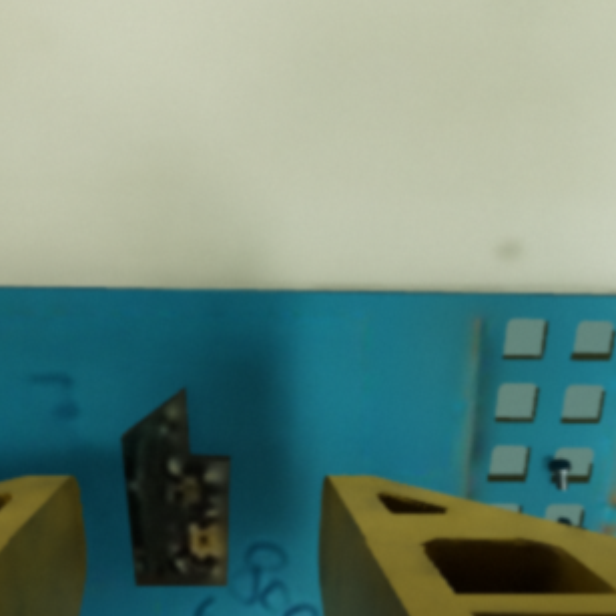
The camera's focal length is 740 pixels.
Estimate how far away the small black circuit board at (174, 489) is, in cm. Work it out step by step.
Actual size ≈ 1.3 cm
Edges: (126, 494), (228, 484)
Apparent size = √((228 − 126)² + (494 − 484)²) = 102 px
Distance = focal length × actual size ÷ apparent size = 740 × 1.3 ÷ 102 = 9.4 cm
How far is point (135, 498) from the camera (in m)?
0.096
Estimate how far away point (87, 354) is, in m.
0.093
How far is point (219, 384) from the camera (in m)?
0.095
